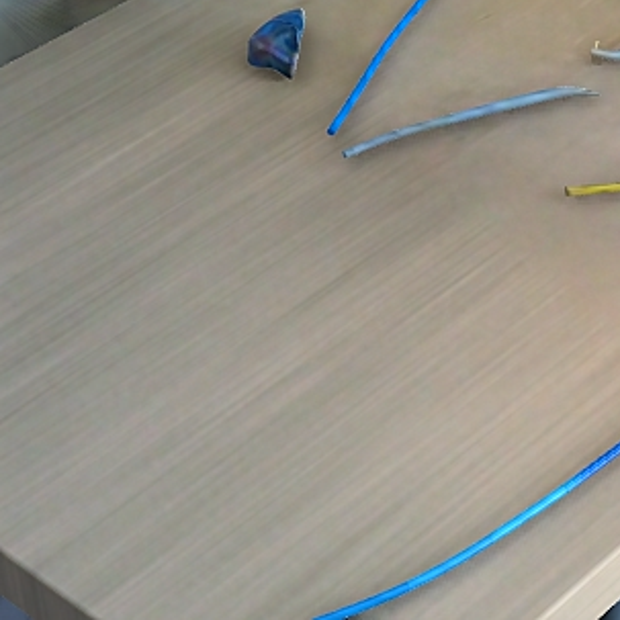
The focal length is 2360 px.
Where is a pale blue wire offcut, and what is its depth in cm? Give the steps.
Pixel: (555, 91)
Opposite edges: (354, 145), (584, 88)
Span in the image = √((584 - 354)² + (145 - 88)²) = 237 px
True span ≈ 10.7 cm
Depth = focal length · true span / span in the image = 2360 · 10.7 / 237 = 106.5 cm
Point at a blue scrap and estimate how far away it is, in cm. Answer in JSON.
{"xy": [267, 43], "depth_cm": 105.0}
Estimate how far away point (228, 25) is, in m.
1.083
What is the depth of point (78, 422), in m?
0.873
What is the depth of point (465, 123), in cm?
102.8
